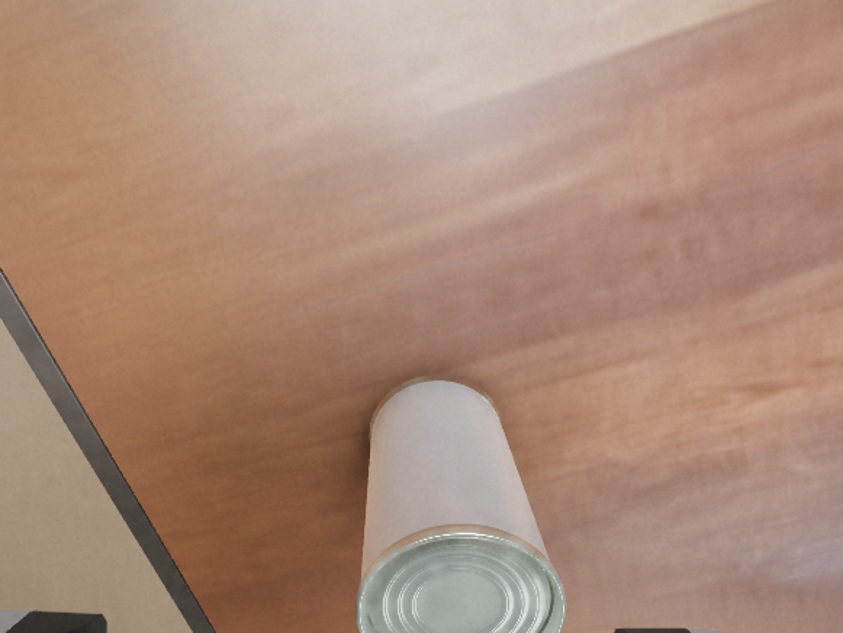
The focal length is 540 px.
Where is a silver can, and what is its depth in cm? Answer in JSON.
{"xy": [425, 571], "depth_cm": 13.8}
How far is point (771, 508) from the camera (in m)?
0.231
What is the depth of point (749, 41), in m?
0.166
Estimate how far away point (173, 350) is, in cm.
21.0
